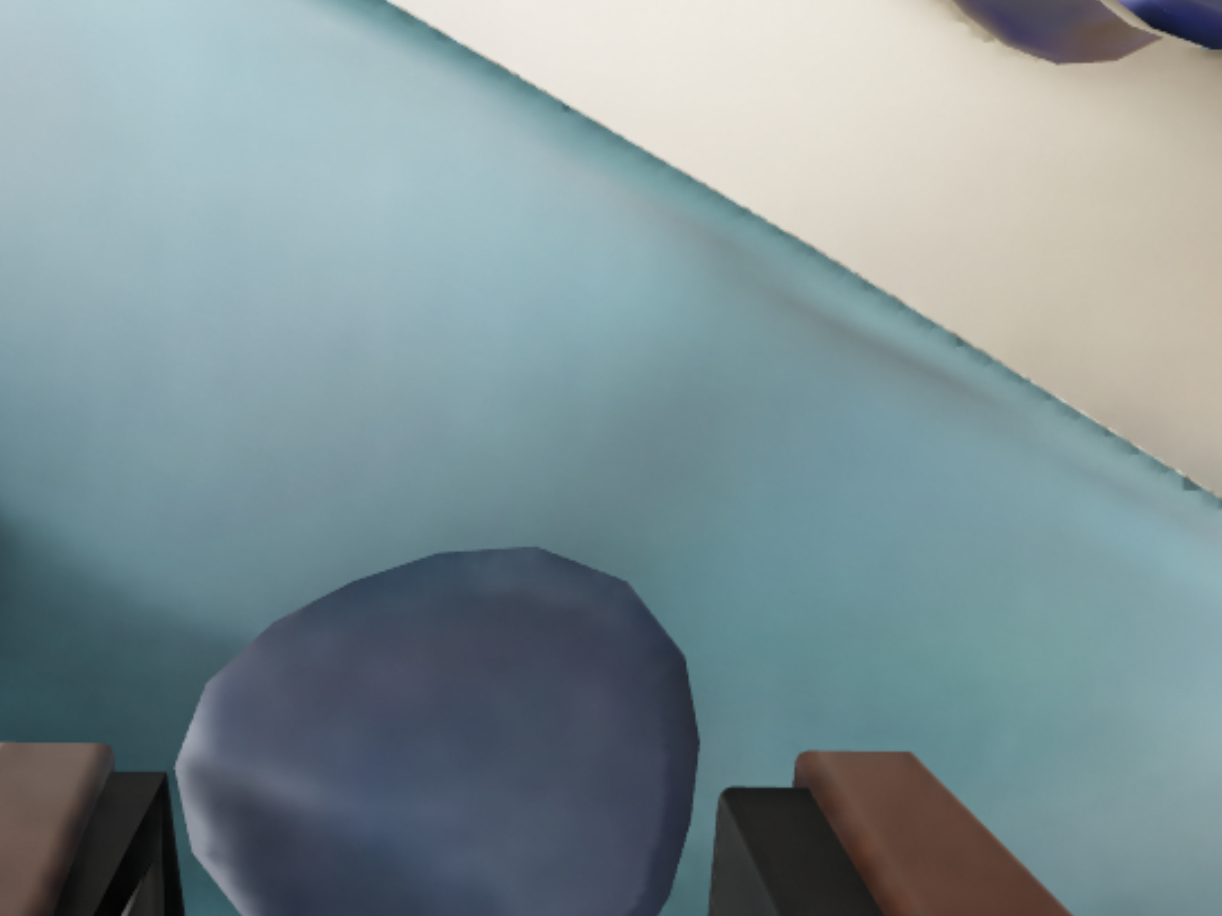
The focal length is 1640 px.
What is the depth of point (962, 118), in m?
0.097
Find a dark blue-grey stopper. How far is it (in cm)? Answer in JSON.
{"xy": [478, 741], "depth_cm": 6.1}
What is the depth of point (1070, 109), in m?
0.097
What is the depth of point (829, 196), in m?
0.099
